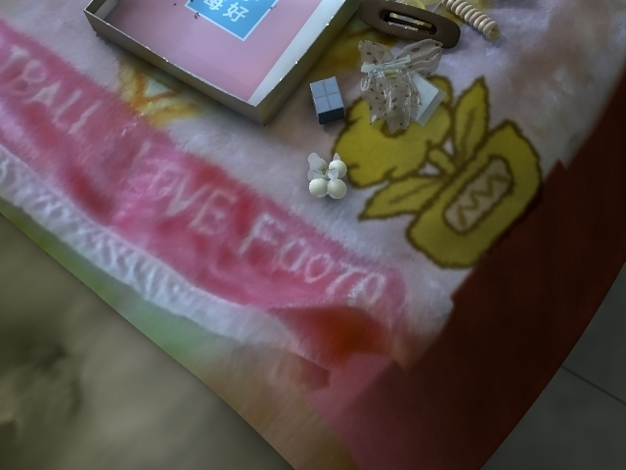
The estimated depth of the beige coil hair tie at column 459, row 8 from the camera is one hundred forty centimetres.
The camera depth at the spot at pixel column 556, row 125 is one hundred thirty-nine centimetres.
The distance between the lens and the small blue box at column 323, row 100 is one hundred thirty-five centimetres.
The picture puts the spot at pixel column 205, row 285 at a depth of one hundred twenty-eight centimetres.
